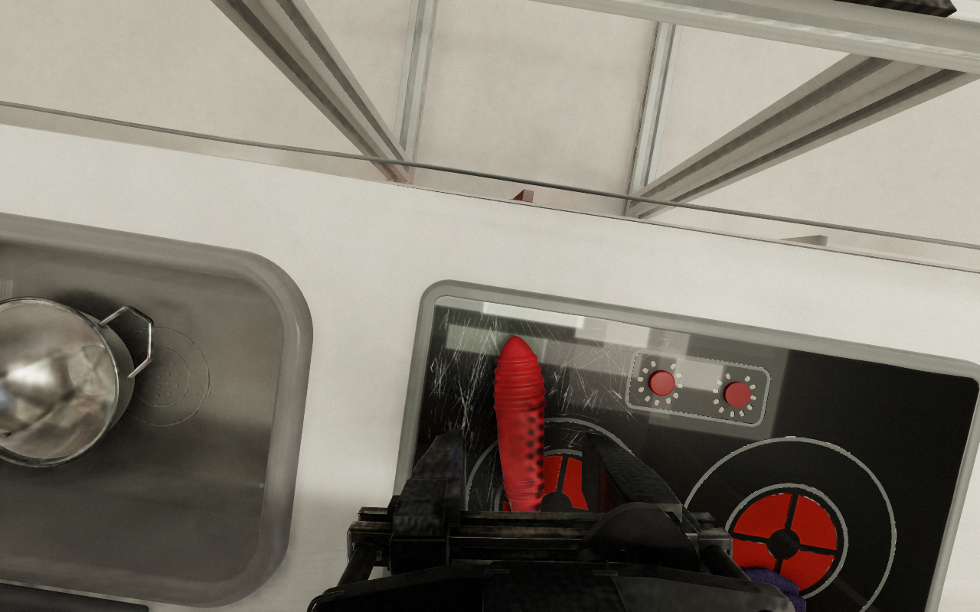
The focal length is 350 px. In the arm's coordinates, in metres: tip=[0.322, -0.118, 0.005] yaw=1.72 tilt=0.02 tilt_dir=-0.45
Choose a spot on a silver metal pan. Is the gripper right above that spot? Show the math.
Silver metal pan: at (88, 384)
Where the gripper would land: (519, 444)
Offset right in the image: about -0.275 m
Offset up in the image: about 0.004 m
Image right, in the arm's axes = (cos(yaw), sin(yaw)) = (cos(1.72), sin(1.72)) = (-0.149, 0.989)
Image up, in the arm's axes = (-sin(yaw), cos(yaw)) = (-0.989, -0.149)
Move = offset right * image right + offset up * image up = -0.275 * (-0.149, 0.989) + 0.004 * (-0.989, -0.149) = (0.037, -0.273) m
New position = tip + move = (0.322, -0.118) + (0.037, -0.273) = (0.359, -0.391) m
Distance to move = sqrt(0.037^2 + (-0.273)^2) = 0.275 m
Lined up (within 0.02 m)? 0.275 >= 0.02, so no
